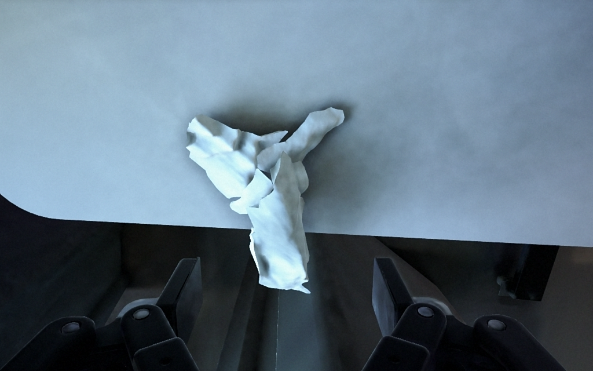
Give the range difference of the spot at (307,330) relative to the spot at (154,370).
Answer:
Relative to the camera, the spot at (307,330) is deeper than the spot at (154,370) by 28.5cm.
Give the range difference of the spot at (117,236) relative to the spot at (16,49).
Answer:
Relative to the camera, the spot at (117,236) is deeper than the spot at (16,49) by 67.0cm.
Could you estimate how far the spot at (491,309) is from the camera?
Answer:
The depth of the spot at (491,309) is 95.8cm.
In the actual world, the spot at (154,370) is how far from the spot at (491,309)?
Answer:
A string stretched from the spot at (154,370) to the spot at (491,309) would measure 103.2cm.
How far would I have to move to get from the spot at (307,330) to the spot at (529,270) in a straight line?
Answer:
The real-world distance between the spot at (307,330) and the spot at (529,270) is approximately 67.6cm.
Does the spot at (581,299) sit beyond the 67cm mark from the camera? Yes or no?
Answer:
yes
